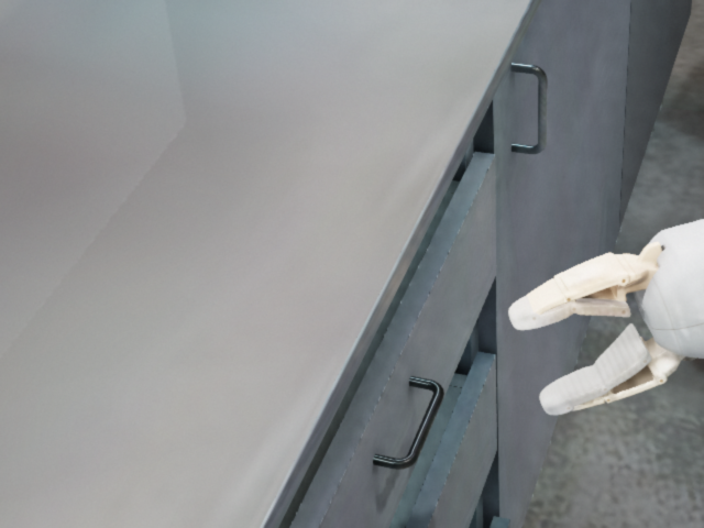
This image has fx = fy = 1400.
How far away does the dark grey panel at (644, 102) sit from the point where this was shot?
2.19 m.
How far away does the spot at (695, 266) sit from the point where this was shot?
0.96 m.
How far away does the spot at (678, 485) sit from the point where this was shot?
1.89 m.
